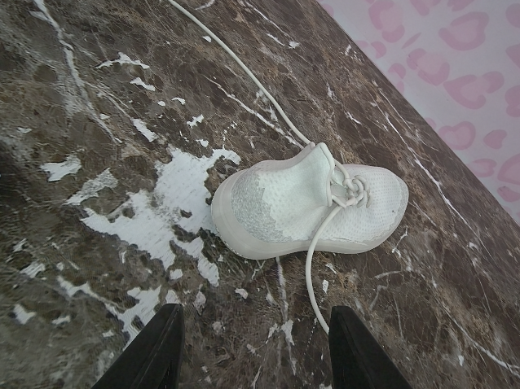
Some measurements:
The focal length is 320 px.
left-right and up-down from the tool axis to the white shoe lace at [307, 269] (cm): right by 3.8; down by 9.8
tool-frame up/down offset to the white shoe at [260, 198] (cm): down by 3.0
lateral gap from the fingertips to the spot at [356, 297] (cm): right by 9.2
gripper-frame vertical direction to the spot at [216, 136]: down
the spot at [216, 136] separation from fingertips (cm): 22.0
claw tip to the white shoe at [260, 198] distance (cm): 12.4
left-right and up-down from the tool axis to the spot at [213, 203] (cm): left by 3.7; down by 4.9
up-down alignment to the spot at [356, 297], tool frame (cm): down by 15.9
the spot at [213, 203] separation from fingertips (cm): 15.7
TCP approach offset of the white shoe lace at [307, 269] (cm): 12.5
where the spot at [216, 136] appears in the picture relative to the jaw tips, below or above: above
